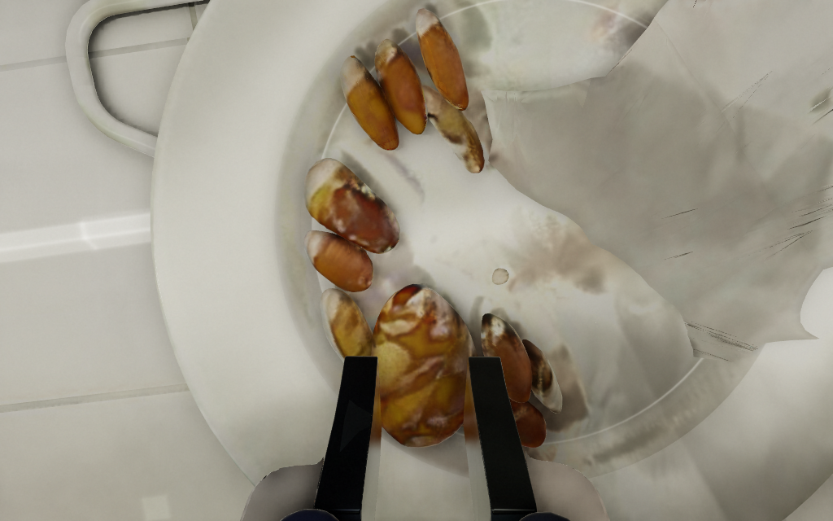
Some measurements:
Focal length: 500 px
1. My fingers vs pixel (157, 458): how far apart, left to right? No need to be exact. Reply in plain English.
It's 9 cm to the left.
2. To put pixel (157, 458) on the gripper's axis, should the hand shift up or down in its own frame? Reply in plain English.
For pointing at pixel (157, 458), the required vertical shift in the gripper's frame is down.
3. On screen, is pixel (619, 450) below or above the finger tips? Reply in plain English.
In the camera image, pixel (619, 450) is below the finger tips.
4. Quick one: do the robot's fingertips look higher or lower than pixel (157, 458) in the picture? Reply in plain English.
In the picture, the robot's fingertips appear higher than pixel (157, 458).
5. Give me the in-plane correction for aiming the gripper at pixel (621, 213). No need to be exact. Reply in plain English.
6 cm to the right and 2 cm up, then it's aligned.
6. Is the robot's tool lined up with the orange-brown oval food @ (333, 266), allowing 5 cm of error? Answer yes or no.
Yes
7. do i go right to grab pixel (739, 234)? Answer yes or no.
Yes
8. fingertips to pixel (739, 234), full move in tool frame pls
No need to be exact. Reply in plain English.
The fingertips will meet pixel (739, 234) after a gripper-frame move of 9 cm to the right, 2 cm up and 4 cm forward.
